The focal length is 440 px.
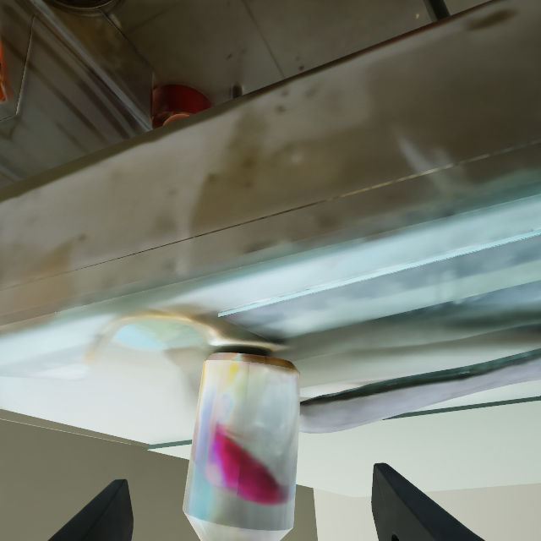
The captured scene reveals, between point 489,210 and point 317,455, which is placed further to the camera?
point 317,455

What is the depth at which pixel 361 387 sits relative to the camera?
102mm

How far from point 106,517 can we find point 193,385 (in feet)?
0.19

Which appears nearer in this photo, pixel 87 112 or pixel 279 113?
pixel 279 113

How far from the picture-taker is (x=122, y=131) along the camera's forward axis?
798mm

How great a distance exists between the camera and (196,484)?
0.10 metres

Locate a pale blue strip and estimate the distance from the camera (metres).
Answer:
[459, 278], 0.085 metres

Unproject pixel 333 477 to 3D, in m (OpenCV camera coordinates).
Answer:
(0.058, 0.189, 0.400)

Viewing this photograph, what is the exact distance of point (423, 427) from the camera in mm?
216

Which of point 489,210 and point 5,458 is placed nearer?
point 489,210

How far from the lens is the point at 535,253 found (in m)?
0.08

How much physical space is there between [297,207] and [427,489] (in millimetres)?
636

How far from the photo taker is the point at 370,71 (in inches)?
3.72

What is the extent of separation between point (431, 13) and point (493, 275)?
2.691ft

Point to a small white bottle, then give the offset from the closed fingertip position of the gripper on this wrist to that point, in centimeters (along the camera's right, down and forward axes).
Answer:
[254,390], offset (0.0, -2.5, -0.2)

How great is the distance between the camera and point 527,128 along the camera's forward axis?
2.86 inches

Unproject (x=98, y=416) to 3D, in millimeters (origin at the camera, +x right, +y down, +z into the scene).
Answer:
(-68, 57, 172)

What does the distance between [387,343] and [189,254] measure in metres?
0.06

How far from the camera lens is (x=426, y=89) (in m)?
0.09
